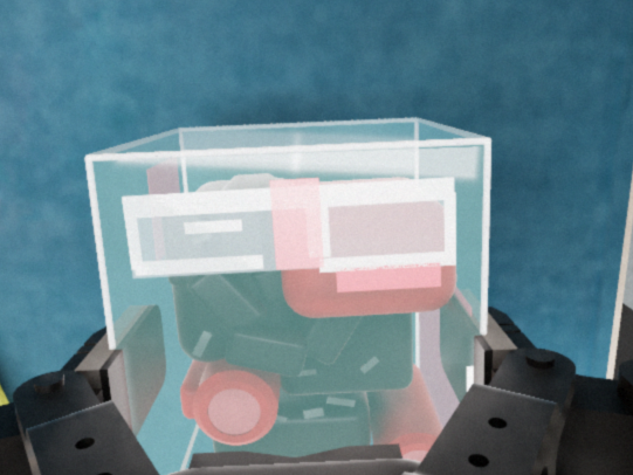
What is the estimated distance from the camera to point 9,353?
0.231 metres

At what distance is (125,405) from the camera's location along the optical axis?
0.119 meters

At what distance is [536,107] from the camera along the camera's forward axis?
211 millimetres

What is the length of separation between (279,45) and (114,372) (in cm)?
13.6

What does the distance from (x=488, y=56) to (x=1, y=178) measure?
192mm

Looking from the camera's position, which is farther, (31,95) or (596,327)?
(596,327)

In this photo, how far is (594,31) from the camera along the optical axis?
20.4 centimetres

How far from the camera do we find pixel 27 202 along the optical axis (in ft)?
0.706

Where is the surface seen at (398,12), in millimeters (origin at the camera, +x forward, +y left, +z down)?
(201, -30, -83)

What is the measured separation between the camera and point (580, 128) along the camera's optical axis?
0.699 feet

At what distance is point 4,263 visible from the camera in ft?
0.726

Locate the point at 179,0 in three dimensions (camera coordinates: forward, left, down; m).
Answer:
(0.198, 0.050, -0.087)

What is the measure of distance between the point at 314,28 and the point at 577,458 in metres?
0.161

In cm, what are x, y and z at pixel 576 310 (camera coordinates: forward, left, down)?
(23.2, -10.7, 3.0)

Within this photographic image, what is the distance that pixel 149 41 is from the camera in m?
0.201

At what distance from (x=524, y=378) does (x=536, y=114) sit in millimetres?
142

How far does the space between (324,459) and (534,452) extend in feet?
0.095

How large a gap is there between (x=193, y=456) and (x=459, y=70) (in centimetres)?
17.1

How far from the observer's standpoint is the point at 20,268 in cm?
22.2

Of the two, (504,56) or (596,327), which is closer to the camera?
(504,56)
